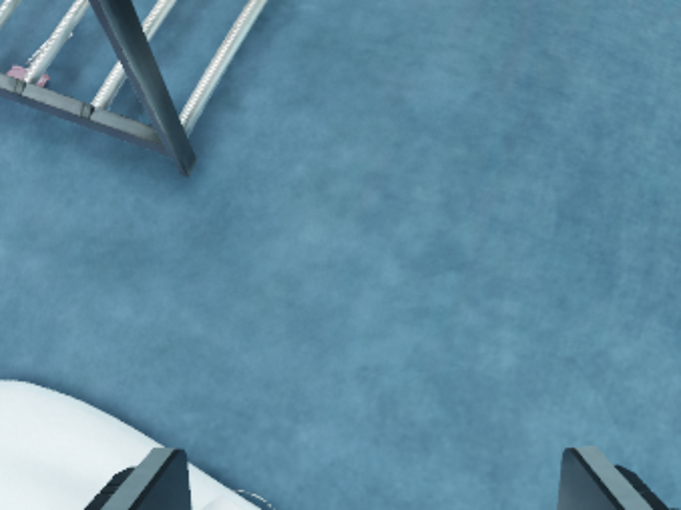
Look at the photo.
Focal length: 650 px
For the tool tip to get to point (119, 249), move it fourteen centimetres to the left, four centimetres up and twenty-one centimetres forward.
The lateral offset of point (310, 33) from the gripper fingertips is four centimetres to the left.
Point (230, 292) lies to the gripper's left.
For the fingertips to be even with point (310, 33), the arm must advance twenty-seven centimetres.
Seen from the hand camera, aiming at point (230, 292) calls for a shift up.
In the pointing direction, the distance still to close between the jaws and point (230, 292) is twenty centimetres.
